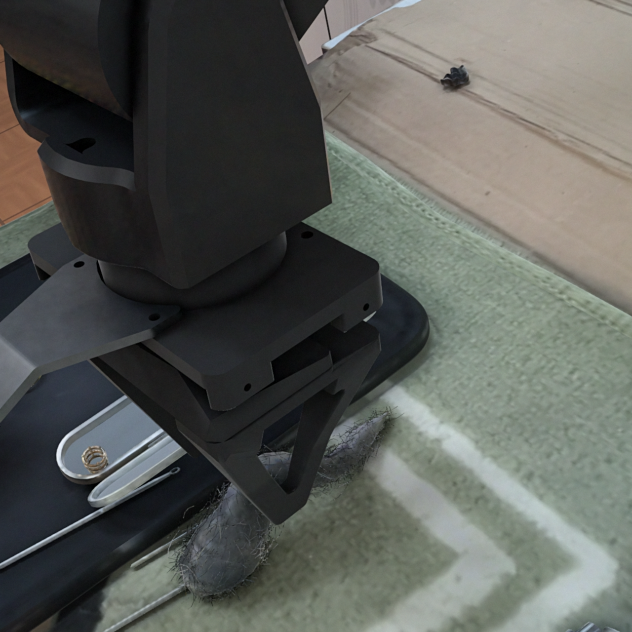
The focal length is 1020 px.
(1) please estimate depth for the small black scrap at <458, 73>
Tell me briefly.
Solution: Estimated at 23.2 inches.
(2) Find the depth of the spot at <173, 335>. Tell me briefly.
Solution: Roughly 11.1 inches.
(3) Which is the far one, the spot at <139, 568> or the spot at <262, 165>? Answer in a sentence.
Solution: It would be the spot at <139, 568>.
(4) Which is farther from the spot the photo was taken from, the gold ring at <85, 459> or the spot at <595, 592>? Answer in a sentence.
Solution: It's the gold ring at <85, 459>.
